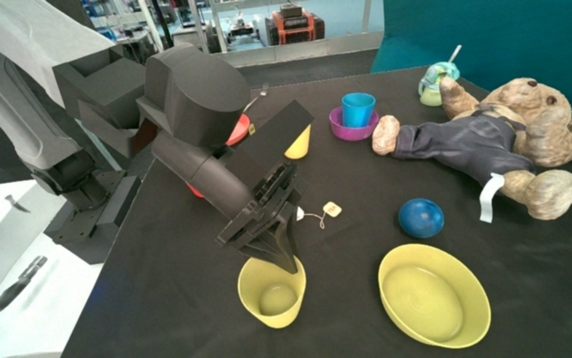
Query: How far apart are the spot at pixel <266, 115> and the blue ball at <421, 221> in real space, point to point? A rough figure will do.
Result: 0.53 metres
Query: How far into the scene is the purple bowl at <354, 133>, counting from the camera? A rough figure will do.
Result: 0.55 metres
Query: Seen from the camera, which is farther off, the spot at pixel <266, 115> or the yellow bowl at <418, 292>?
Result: The spot at pixel <266, 115>
